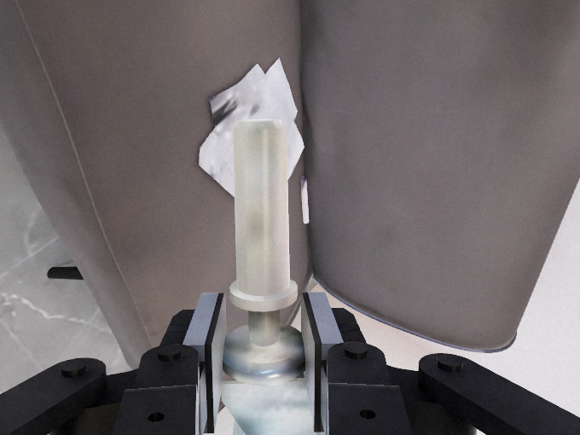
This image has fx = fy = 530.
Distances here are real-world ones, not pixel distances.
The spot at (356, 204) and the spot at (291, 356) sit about 108 cm from each other.
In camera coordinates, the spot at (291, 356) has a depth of 14 cm.
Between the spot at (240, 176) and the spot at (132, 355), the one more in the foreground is the spot at (240, 176).
